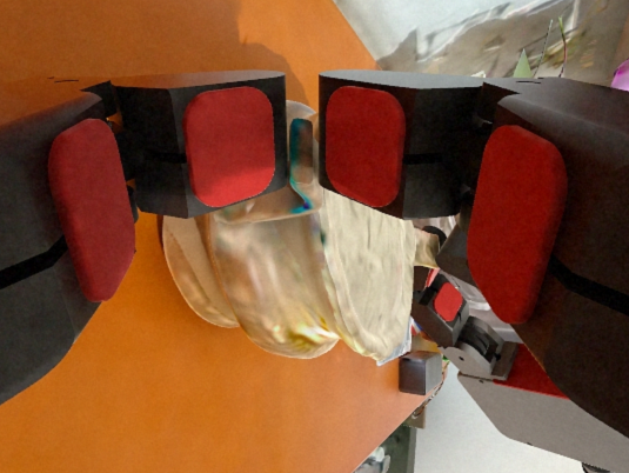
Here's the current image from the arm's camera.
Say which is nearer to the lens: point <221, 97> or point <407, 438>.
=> point <221, 97>
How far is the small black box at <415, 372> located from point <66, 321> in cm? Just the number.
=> 65.8
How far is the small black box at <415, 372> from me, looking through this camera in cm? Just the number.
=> 66.2
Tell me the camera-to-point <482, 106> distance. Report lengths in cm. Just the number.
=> 10.2
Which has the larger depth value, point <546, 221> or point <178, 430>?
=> point <178, 430>
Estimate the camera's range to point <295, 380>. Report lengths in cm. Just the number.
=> 39.2
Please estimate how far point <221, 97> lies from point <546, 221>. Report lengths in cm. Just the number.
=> 8.6
